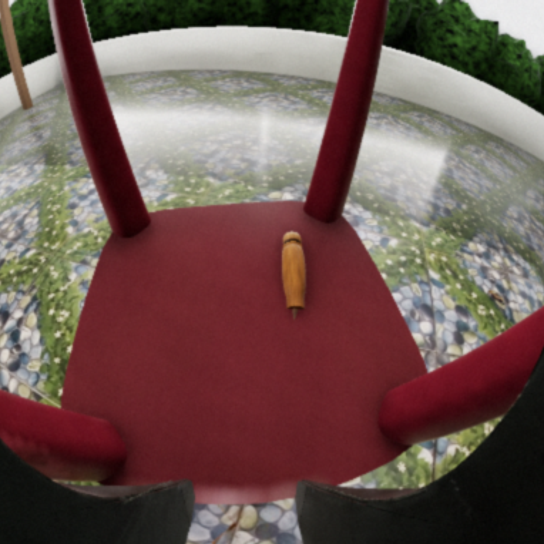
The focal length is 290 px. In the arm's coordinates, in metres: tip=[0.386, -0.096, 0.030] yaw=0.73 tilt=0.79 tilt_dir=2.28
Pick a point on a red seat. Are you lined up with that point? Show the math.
Red seat: pixel (312, 390)
Spot straight below the gripper: (244, 475)
Offset right in the image ≈ 0.048 m
Offset up in the image ≈ 0.059 m
Image right, in the arm's axes = (cos(yaw), sin(yaw)) = (cos(0.73), sin(0.73)) = (0.745, 0.667)
Image up, in the arm's axes = (-sin(yaw), cos(yaw)) = (-0.667, 0.745)
Move = offset right × image right + offset up × image up = 0.048 × (0.745, 0.667) + 0.059 × (-0.667, 0.745) = (-0.004, 0.076) m
Target = tip + move = (0.386, -0.096) + (-0.004, 0.076) = (0.382, -0.020) m
Length of the move = √((-0.004)² + 0.076²) = 0.076 m
Lined up (within 0.02 m)? 0.076 ≥ 0.02, so no
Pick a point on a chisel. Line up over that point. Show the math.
Chisel: pixel (291, 279)
Spot straight below the gripper: (244, 475)
Offset right in the image ≈ 0.039 m
Offset up in the image ≈ 0.154 m
Image right, in the arm's axes = (cos(yaw), sin(yaw)) = (cos(0.73), sin(0.73)) = (0.745, 0.667)
Image up, in the arm's axes = (-sin(yaw), cos(yaw)) = (-0.667, 0.745)
Move = offset right × image right + offset up × image up = 0.039 × (0.745, 0.667) + 0.154 × (-0.667, 0.745) = (-0.074, 0.141) m
Target = tip + move = (0.386, -0.096) + (-0.074, 0.141) = (0.312, 0.045) m
Length of the move = √((-0.074)² + 0.141²) = 0.159 m
Lined up already (within 0.02 m)? 0.159 ≥ 0.02, so no
